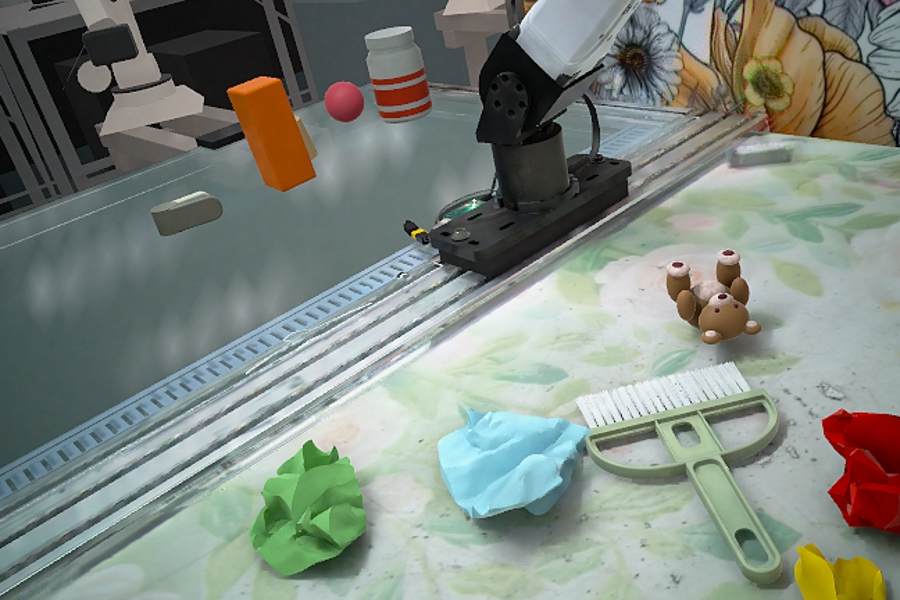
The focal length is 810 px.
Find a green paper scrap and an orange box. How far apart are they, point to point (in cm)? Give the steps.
Green paper scrap: at (310, 502), depth ≈ 41.5 cm
Orange box: at (267, 131), depth ≈ 86.5 cm
Offset in the image plane ≈ 32.5 cm
Depth offset = 86.5 - 41.5 = 45.0 cm
Total distance = √(offset in the image plane² + depth offset²) = √(32.5² + 45.0²) = 55.5 cm
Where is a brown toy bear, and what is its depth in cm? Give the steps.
Location: (709, 307)
Edge pixels: (678, 308), (748, 288)
Size in pixels = √((748 - 678)² + (308 - 288)²) = 73 px
Real size ≈ 4.6 cm
Depth = focal length × real size / size in pixels = 810 × 4.6 / 73 = 51.0 cm
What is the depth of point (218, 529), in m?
0.440
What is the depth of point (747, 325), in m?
0.494
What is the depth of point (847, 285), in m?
0.550
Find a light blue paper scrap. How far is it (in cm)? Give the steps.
Location: (522, 446)
Edge pixels: (439, 460), (572, 471)
Size in pixels = √((572 - 439)² + (471 - 460)²) = 133 px
Real size ≈ 7.3 cm
Depth = focal length × real size / size in pixels = 810 × 7.3 / 133 = 44.5 cm
